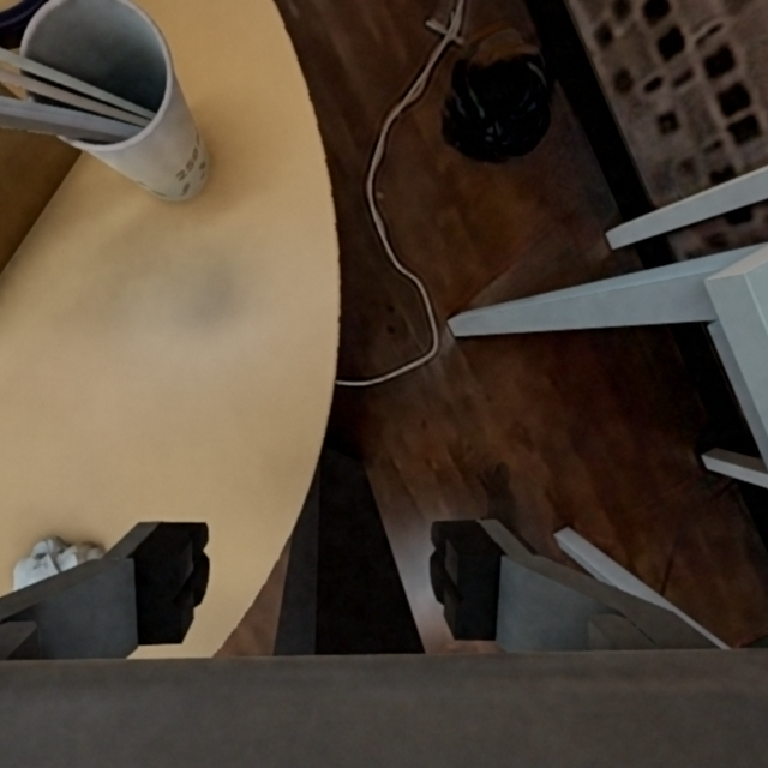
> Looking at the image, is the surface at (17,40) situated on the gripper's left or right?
left
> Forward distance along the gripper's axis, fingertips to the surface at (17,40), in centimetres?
21.8
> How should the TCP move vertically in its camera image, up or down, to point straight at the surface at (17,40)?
up
